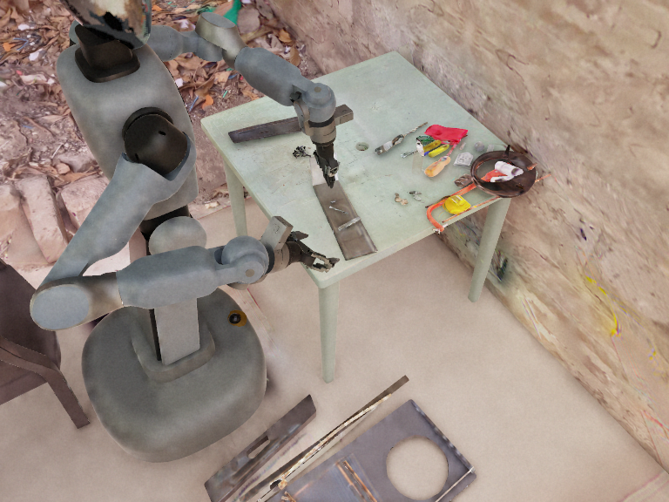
Now determine: the red cloth seen at (x=443, y=137) or the surface at (x=113, y=140), which is farther from the camera? Answer in a sentence.
The red cloth seen at (x=443, y=137) is the farther one.
How far does the surface at (x=235, y=213) lie from the point of view of this shot? No need to be exact. Answer in a sentence.
That's 2.4 m.
The long metal plate seen at (x=262, y=128) or the surface at (x=650, y=67): which one is nearer the camera? Answer in a sentence.
The surface at (x=650, y=67) sits closer.
Ranking the surface at (x=426, y=431) and the surface at (x=325, y=297) by distance from the camera, which comes out farther? Answer in a sentence.
The farther one is the surface at (x=426, y=431).
What's the distance from my viewpoint to the yellow tape measure seen at (x=456, y=206)? No need to be exact. Tell me briefly.
Depth: 1.8 m.
What is the distance between the camera and the dark oval ring seen at (x=516, y=187)? No need to be exact. Tell me briefly.
Depth: 1.8 m.
Give me the depth of the surface at (x=545, y=22). No need to be exact. Tell me briefly.
1.7 m or so.
